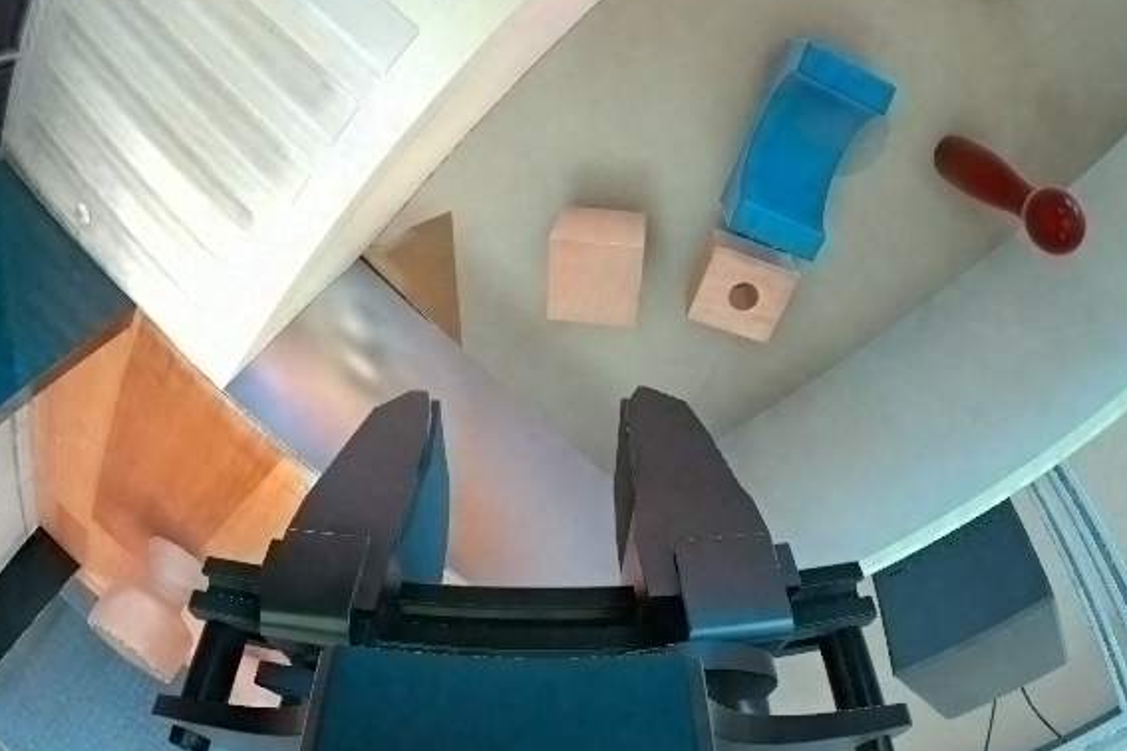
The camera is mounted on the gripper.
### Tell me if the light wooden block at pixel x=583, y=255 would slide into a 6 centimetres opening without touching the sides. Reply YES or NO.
YES

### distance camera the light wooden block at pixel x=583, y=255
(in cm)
around 17 centimetres

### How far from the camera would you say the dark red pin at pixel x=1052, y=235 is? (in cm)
around 10 centimetres

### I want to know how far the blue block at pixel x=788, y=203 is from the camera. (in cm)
around 16 centimetres

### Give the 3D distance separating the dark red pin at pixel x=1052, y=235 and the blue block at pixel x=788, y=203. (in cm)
around 8 centimetres

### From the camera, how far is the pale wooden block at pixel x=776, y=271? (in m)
around 0.17 metres

